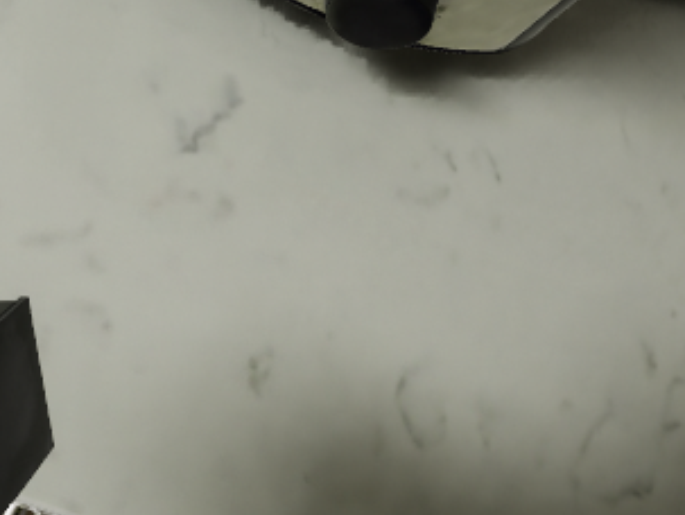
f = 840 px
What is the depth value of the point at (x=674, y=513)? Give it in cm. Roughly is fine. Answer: The depth is 27 cm.
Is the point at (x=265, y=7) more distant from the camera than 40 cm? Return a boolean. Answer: false
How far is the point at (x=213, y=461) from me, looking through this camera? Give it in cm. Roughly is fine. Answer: Around 21 cm.
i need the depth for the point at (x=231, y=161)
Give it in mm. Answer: Around 229 mm.
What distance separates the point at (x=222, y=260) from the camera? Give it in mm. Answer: That's 221 mm.
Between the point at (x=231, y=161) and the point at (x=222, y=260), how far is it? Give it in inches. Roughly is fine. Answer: Best guess: 1 in.
